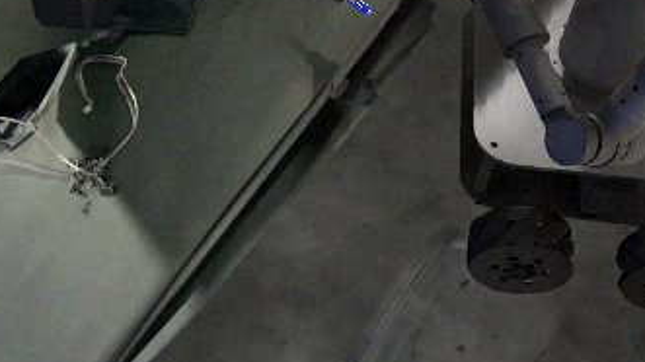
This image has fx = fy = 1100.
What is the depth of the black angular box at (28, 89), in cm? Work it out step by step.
True size: about 7.6 cm
Edges: (9, 72), (45, 105)
Apparent size = sqrt((45 - 9)^2 + (105 - 72)^2) = 49 px
Distance from the camera = focal length * true size / apparent size = 1100 * 7.6 / 49 = 170.6 cm
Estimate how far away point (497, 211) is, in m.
1.904
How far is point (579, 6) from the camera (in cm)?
181.9
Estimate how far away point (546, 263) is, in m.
1.880
